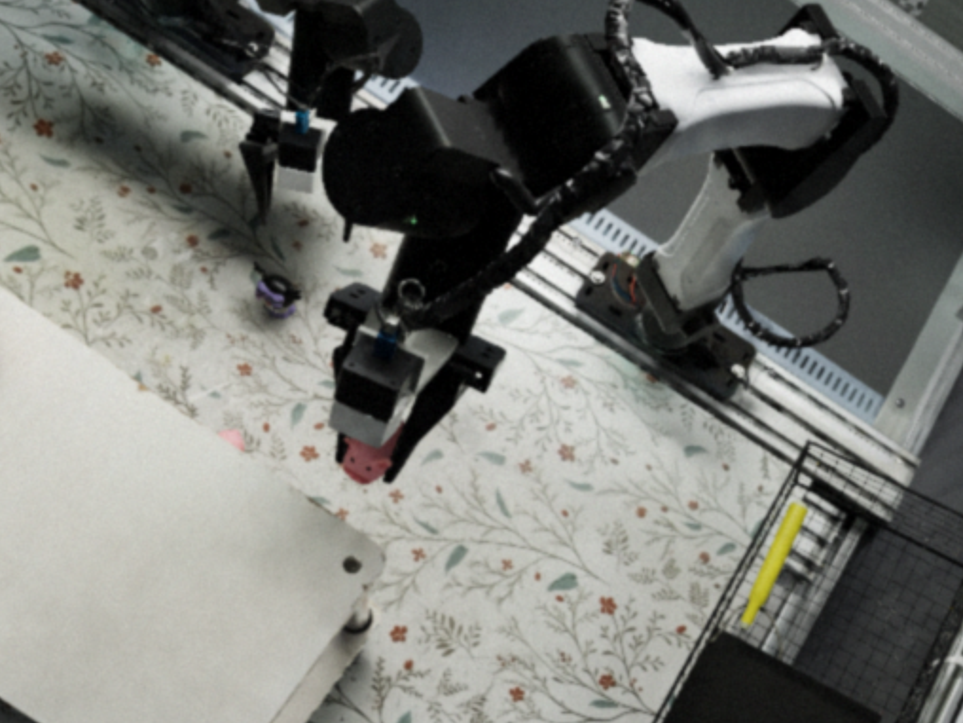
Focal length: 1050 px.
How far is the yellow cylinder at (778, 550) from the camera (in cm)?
83.6
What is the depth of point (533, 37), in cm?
119.6
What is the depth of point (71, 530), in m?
0.637
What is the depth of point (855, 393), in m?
1.188
